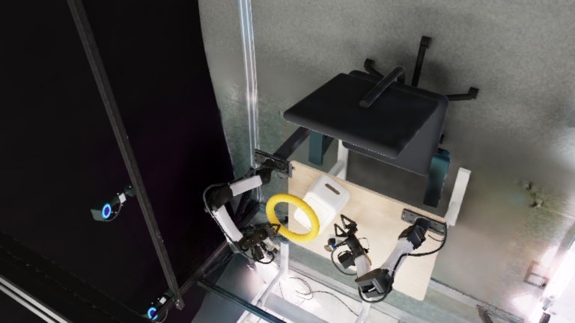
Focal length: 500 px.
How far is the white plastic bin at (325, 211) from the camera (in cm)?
231.1
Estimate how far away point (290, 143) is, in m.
2.64
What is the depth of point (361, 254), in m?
2.23
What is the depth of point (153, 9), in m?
2.70
